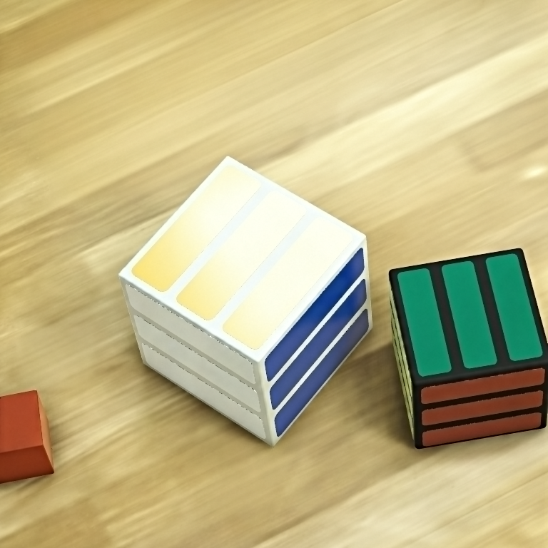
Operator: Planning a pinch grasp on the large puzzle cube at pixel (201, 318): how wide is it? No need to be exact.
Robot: My estimate is 10 cm.
